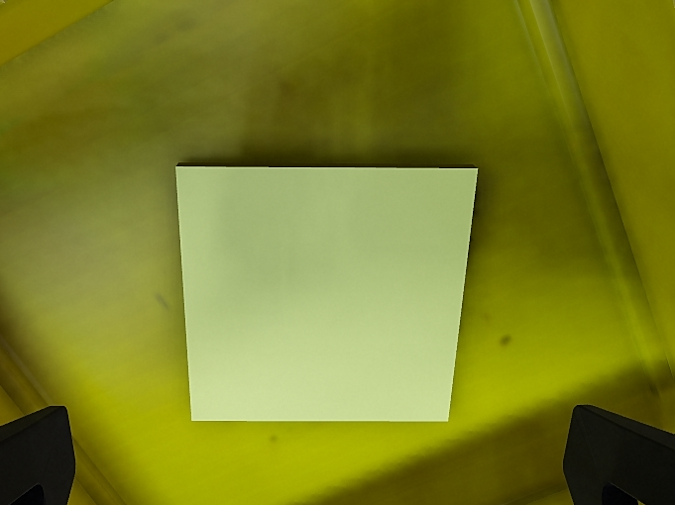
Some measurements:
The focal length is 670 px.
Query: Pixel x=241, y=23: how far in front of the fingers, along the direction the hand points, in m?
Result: around 0.07 metres
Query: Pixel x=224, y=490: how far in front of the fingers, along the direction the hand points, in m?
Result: around 0.07 metres
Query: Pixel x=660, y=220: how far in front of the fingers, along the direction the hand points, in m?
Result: around 0.05 metres
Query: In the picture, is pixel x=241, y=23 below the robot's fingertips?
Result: no
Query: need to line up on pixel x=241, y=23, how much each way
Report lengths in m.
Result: left by 0.02 metres, then up by 0.07 metres
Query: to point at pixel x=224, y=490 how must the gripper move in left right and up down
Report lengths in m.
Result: left by 0.03 metres, then down by 0.07 metres
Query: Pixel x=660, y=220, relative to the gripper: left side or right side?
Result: right
